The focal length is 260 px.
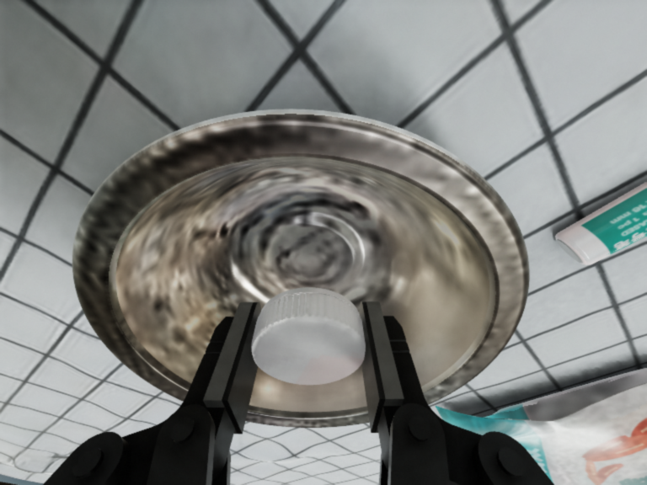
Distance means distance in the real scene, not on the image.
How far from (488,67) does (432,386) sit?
0.375 ft

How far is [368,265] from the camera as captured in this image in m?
0.121

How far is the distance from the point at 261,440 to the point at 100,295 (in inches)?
10.05

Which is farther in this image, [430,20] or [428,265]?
[428,265]

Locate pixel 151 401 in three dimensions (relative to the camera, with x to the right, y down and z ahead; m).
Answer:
(-0.138, 0.127, 0.204)

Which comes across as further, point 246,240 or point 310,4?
point 246,240

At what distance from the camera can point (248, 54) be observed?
77mm

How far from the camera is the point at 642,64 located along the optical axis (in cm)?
7.8

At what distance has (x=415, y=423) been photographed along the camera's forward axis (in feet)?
0.201

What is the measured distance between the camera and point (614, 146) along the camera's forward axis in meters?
0.092

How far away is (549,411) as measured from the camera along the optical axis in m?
0.167

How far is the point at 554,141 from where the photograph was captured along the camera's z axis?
0.299 feet

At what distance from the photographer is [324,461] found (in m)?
0.282

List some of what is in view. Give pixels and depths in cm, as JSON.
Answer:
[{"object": "green marker", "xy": [623, 217], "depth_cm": 9.5}]

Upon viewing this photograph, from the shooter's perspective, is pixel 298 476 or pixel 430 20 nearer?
pixel 430 20

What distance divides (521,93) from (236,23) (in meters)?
0.091

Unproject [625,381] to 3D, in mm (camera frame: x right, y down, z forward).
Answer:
(186, 85, 157)

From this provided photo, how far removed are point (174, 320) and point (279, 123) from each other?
92 millimetres
